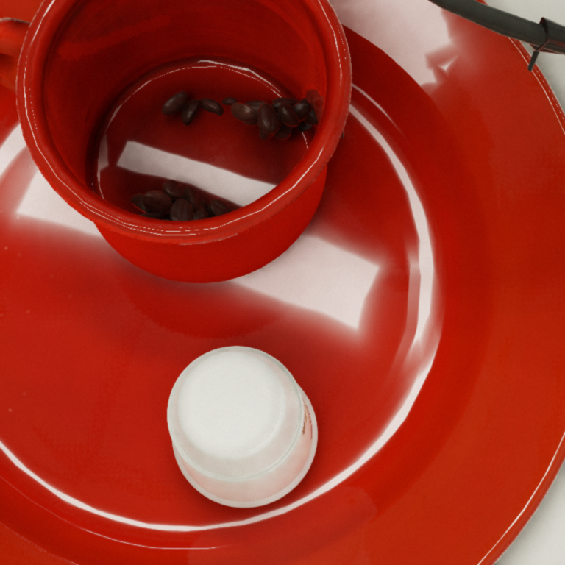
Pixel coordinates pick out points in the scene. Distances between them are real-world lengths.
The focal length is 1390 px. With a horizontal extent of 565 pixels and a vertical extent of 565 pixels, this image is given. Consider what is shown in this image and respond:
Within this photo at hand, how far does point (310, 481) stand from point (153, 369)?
6.1 centimetres

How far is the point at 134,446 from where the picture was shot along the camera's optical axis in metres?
0.435

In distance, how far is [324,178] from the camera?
0.440 m

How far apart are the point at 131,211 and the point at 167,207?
0.027m

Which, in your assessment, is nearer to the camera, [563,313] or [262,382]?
[262,382]

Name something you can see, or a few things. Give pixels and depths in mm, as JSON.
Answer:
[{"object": "small shaker bottle", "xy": [262, 491], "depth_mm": 411}]

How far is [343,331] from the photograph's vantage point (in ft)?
1.450

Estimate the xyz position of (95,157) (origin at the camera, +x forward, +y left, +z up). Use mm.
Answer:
(456, 61, 41)

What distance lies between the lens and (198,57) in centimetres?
46.2

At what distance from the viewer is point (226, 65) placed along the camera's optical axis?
0.462 metres

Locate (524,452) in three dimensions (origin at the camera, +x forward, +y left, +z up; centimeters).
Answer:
(41.5, -7.2, -5.1)

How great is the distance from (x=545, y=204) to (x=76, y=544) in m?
0.179

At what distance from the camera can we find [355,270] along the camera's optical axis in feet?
1.465

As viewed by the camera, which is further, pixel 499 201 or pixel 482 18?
pixel 499 201

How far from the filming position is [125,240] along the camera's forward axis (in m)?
0.409

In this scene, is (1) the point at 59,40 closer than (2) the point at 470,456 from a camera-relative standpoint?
Yes

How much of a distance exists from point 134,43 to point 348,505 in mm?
159

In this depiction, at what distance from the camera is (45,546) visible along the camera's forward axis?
1.380ft
